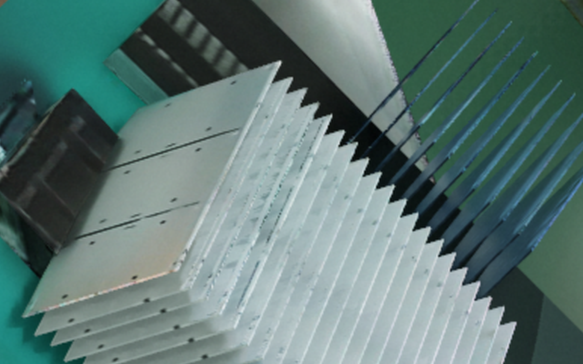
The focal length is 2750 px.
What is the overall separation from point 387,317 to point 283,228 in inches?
3.68

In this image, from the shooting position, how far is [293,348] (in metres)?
1.762

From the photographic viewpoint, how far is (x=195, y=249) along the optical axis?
5.721 ft

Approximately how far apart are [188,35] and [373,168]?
0.190 meters

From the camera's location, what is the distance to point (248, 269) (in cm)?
177.0

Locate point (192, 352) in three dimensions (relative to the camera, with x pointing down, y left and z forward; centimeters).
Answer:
(10.8, 6.3, 174.1)

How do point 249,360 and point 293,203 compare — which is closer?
point 249,360

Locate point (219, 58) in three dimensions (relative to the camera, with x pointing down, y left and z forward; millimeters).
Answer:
(-93, 54, 2065)

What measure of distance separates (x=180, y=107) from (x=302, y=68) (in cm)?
24.8

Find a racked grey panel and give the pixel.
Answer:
[120, 215]

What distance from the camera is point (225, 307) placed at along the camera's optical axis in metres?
1.742

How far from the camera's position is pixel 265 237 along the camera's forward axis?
70.67 inches

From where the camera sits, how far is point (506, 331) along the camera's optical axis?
192.4cm

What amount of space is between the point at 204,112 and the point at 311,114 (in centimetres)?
7.4

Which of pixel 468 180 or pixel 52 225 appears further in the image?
pixel 468 180

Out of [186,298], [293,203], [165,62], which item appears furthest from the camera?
[165,62]

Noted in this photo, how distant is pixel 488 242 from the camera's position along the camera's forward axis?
213.2cm

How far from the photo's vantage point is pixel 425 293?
1.893m
